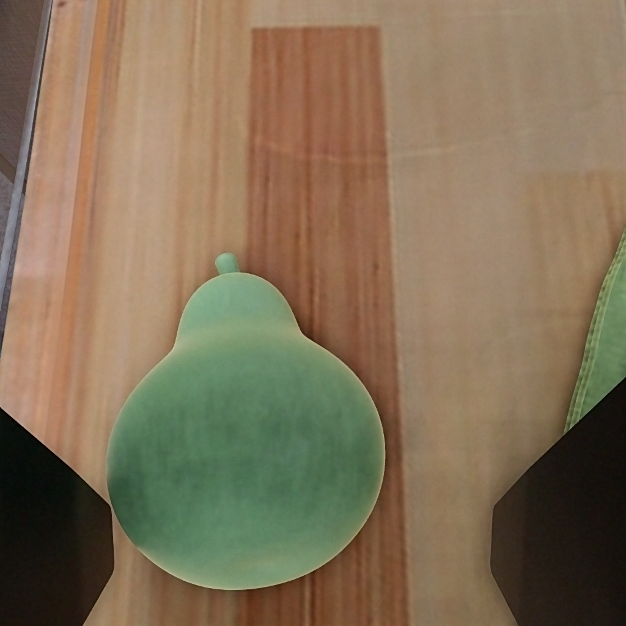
> After a 1.9 centimetres push forward along its pointing axis, is the end effector still shy of the spot at (494,233)? (Y/N)
Y
> How far must the arm move sideways so the gripper is aligned with the spot at (494,233)? Round it. Write numbers in words.
Right four centimetres
> Estimate the distance from the fingertips to the spot at (579,74). Round it. Write numbers in words.
Twelve centimetres
